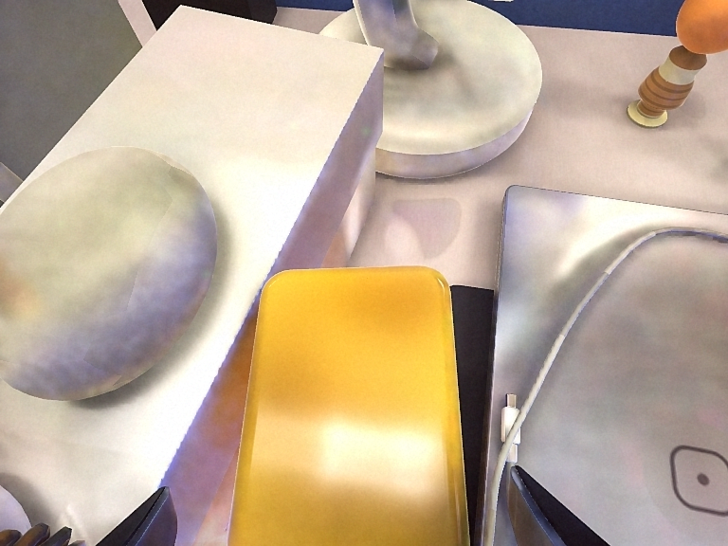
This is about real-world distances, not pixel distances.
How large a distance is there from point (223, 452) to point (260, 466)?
60 mm

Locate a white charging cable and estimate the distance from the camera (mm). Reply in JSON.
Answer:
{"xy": [513, 419], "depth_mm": 211}

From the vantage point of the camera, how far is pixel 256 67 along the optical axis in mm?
200

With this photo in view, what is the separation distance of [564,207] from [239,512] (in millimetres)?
257

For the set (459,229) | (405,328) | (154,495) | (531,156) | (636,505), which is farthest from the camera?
(531,156)

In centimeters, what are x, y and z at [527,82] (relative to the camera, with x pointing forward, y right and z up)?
(30.9, 12.0, 14.0)

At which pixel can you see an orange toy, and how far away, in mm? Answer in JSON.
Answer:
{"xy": [692, 27], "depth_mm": 263}

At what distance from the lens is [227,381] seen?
0.479 feet

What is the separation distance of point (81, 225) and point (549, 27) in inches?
16.99

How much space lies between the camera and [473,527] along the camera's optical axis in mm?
215

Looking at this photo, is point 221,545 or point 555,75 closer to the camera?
point 221,545

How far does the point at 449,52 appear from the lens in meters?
0.32

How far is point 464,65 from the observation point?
31.6 centimetres

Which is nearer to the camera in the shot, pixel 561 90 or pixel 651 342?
pixel 651 342

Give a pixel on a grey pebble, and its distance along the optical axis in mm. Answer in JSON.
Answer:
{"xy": [116, 227], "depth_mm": 118}

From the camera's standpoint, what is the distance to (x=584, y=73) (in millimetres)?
364

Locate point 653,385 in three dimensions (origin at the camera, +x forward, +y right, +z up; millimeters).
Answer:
(223, 154, -60)

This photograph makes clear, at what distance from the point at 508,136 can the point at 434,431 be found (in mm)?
252

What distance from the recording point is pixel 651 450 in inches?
8.23

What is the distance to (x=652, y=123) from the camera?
331mm
